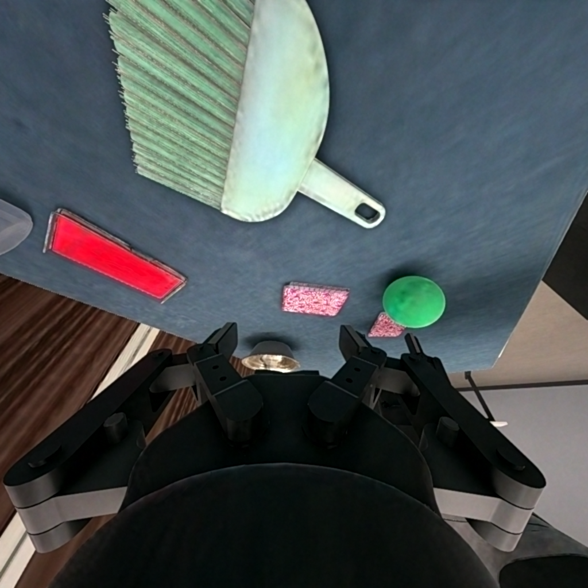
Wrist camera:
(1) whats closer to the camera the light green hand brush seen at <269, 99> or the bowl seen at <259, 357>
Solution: The light green hand brush
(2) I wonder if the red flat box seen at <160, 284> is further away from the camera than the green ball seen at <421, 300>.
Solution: Yes
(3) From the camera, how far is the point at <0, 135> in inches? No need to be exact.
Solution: About 5 inches
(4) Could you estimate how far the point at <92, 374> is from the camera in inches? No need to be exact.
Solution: About 19 inches
